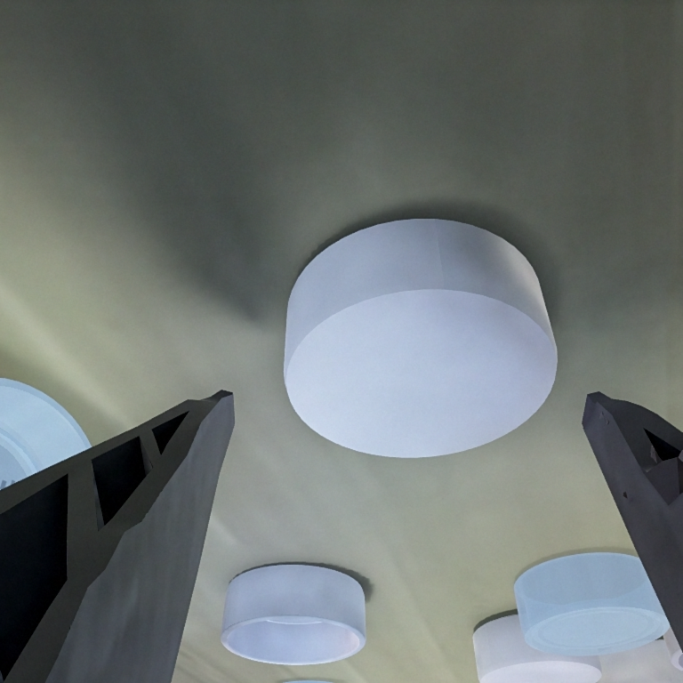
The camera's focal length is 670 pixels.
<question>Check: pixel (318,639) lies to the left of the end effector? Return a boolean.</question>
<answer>true</answer>
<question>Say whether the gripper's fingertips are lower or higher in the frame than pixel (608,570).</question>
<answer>The gripper's fingertips are higher in the frame.</answer>
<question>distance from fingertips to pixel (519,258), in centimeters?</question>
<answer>Approximately 2.3 cm.</answer>
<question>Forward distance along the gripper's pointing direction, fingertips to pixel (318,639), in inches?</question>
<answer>About 1.9 in along the axis.</answer>
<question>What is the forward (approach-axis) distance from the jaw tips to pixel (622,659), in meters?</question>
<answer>About 0.060 m.</answer>
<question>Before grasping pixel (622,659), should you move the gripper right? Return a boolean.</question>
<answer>true</answer>
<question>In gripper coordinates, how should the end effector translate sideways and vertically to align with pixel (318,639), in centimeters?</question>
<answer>Shift 1.4 cm left and 10.0 cm down.</answer>
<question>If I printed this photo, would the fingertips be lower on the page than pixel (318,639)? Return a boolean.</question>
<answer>False.</answer>
